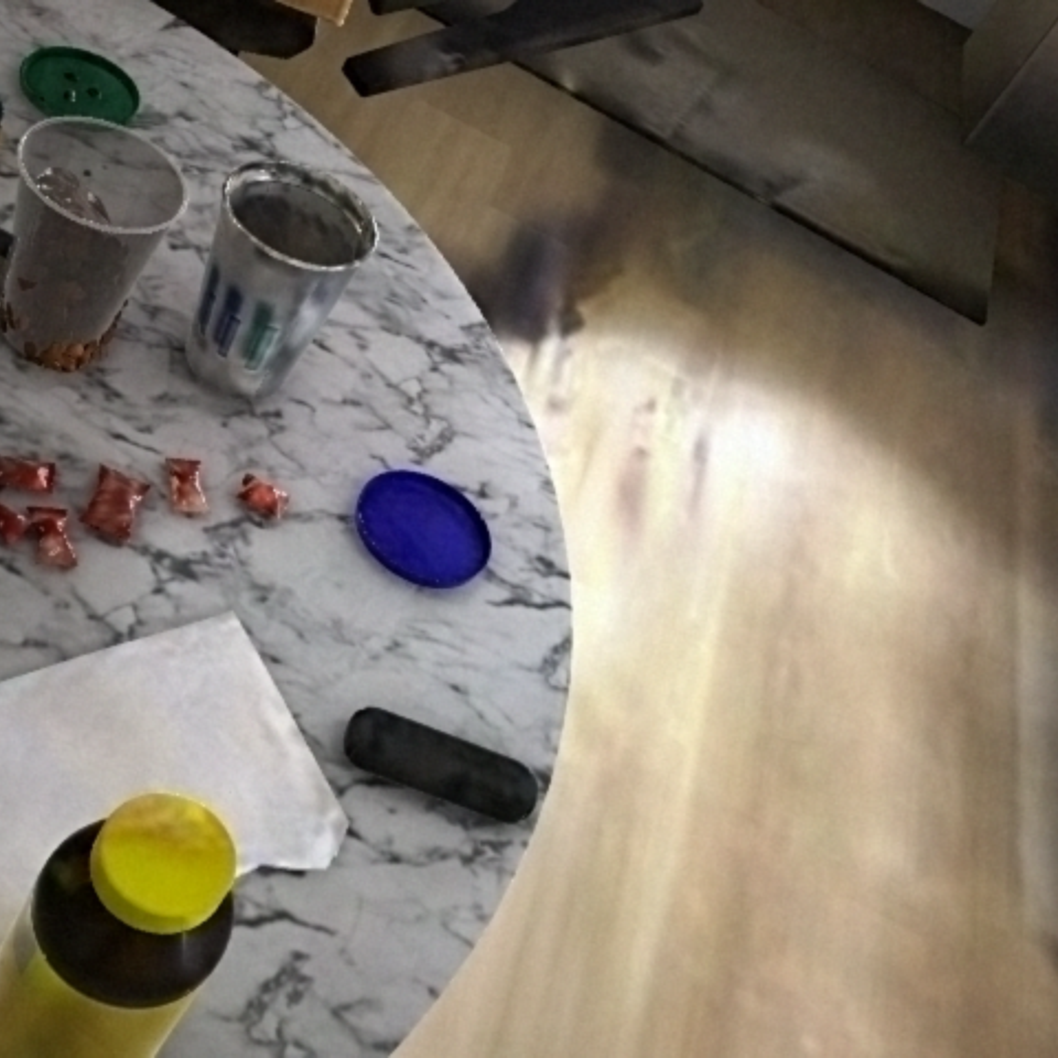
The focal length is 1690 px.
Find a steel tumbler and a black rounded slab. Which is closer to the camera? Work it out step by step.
Steel tumbler: at (267, 232), depth ≈ 104.1 cm
Black rounded slab: at (415, 754), depth ≈ 88.8 cm
Comparison: 88.8 < 104.1
Answer: black rounded slab
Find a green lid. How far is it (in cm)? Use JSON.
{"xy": [120, 104], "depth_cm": 120.0}
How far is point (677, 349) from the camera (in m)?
2.62
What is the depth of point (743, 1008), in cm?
183.5
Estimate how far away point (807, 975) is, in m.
1.90
